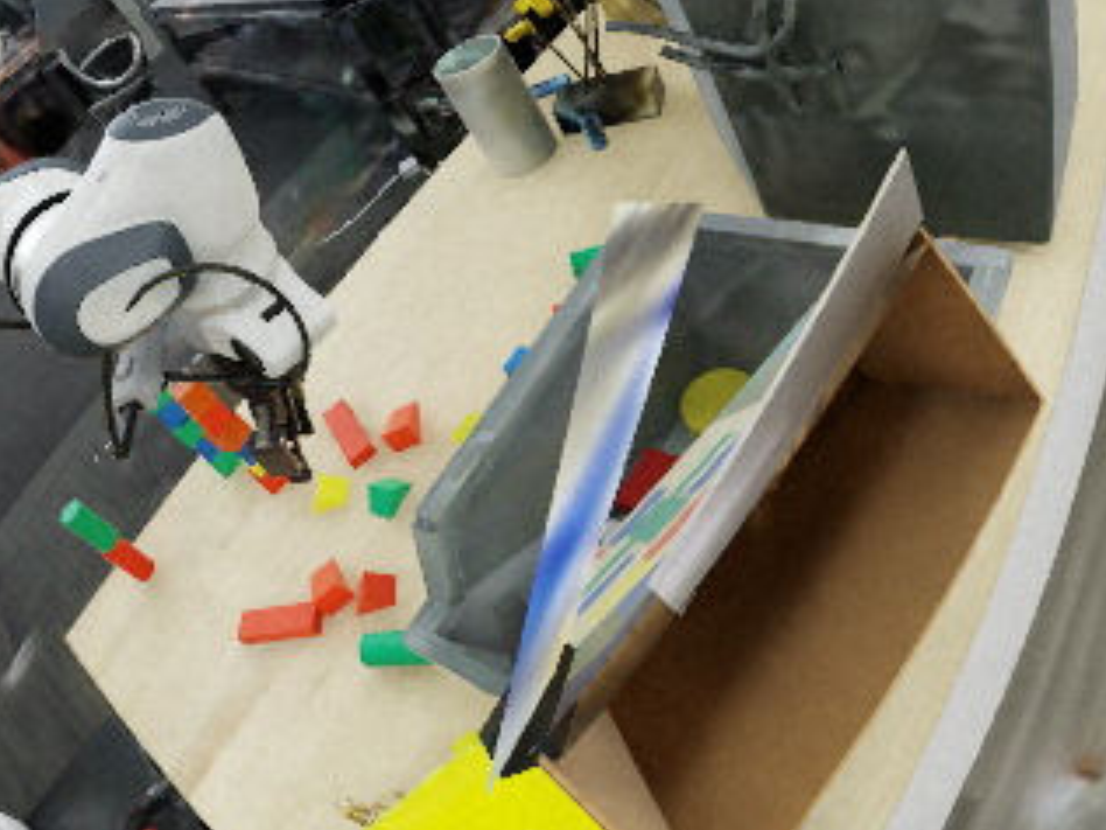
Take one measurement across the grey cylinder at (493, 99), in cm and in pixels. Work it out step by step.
Real span ≈ 17.8 cm
Edges: (461, 45), (535, 169)
Apparent span = √((535 − 461)² + (169 − 45)²) = 144 px
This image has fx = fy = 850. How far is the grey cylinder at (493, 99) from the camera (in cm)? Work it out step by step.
Distance from the camera = focal length × real span ÷ apparent span = 850 × 17.8 ÷ 144 = 105.1 cm
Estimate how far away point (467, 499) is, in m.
0.517
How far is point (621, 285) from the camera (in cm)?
33.4
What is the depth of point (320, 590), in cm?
70.2
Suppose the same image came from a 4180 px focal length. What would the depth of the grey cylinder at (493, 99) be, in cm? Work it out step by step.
Distance from the camera = focal length × real span ÷ apparent span = 4180 × 17.8 ÷ 144 = 516.7 cm
